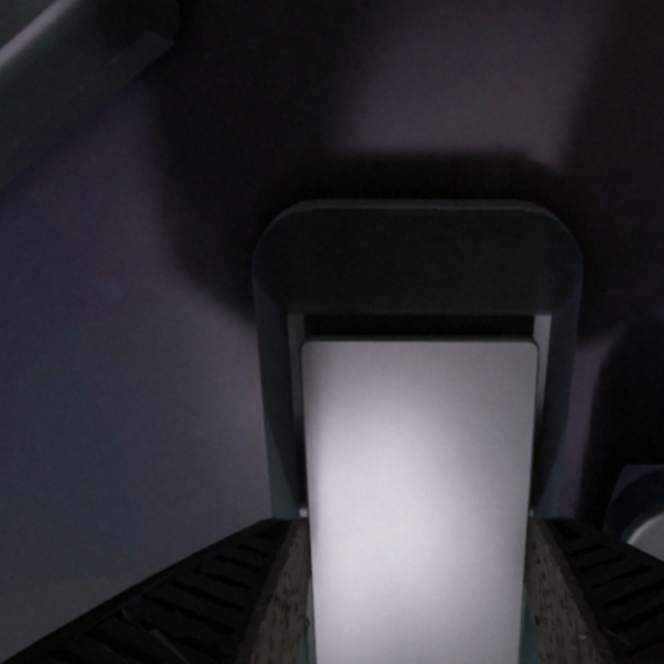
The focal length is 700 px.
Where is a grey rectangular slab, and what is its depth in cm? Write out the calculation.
Pixel: (380, 503)
Endpoints: (306, 499), (529, 499)
Span in the image = 529 − 306 = 223 px
Real span ≈ 2.8 cm
Distance from the camera = focal length × real span / span in the image = 700 × 2.8 / 223 = 8.8 cm
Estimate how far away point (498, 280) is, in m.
0.091
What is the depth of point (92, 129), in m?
0.102
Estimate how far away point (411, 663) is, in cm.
9.7
